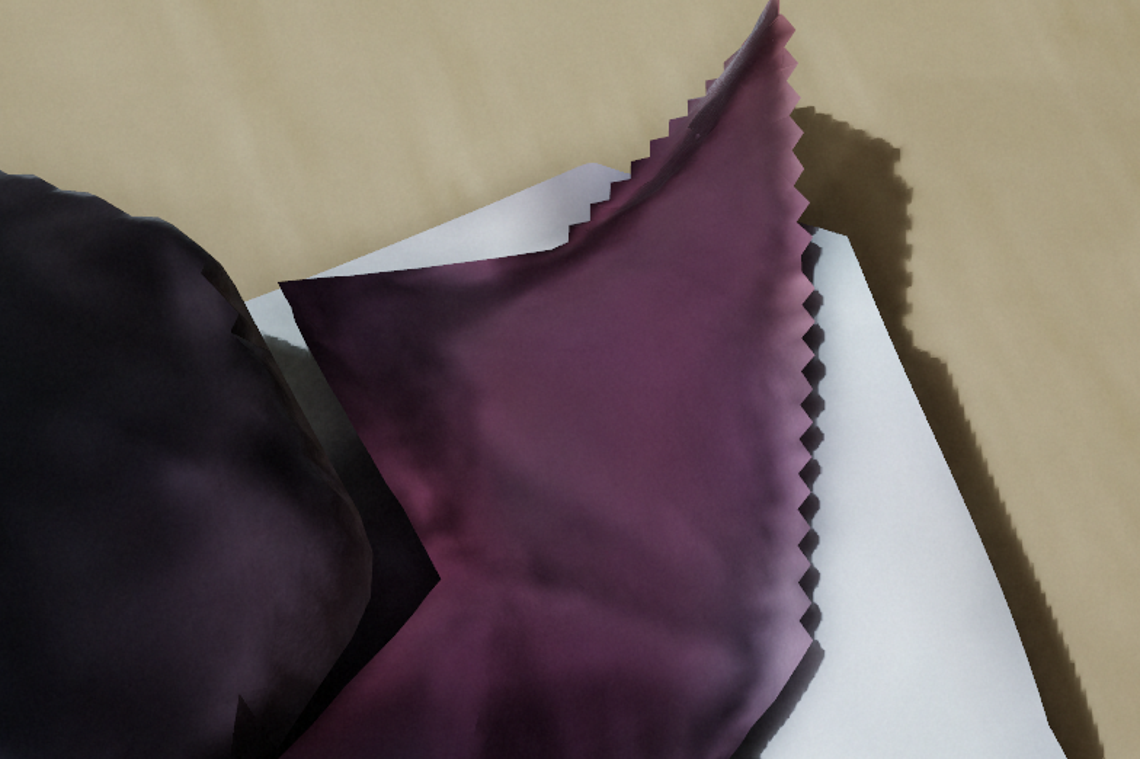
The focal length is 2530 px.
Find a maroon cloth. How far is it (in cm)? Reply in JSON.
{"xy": [621, 346], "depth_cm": 27.0}
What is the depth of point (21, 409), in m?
0.245
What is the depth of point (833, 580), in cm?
26.0
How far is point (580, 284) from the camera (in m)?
0.282
